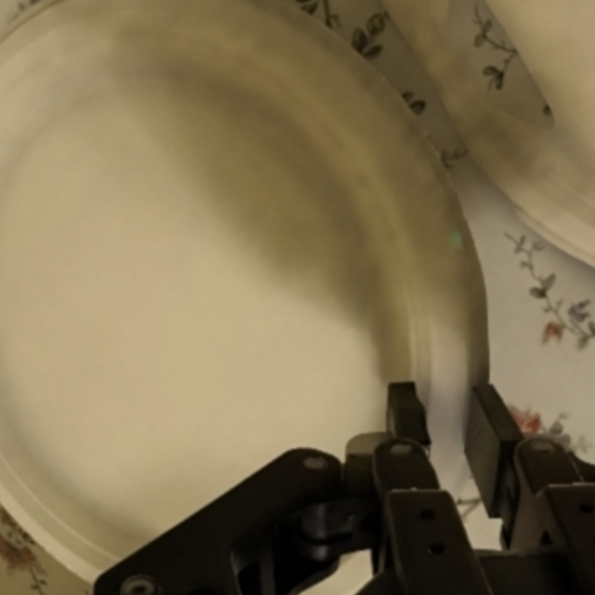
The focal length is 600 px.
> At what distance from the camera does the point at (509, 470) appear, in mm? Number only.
126
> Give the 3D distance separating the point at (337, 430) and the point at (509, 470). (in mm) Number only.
80
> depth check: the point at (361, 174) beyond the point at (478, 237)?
No.
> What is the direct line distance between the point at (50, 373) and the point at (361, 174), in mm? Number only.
163
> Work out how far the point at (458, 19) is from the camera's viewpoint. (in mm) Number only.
205
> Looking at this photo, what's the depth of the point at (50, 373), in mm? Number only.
244
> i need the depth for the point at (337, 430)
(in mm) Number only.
198
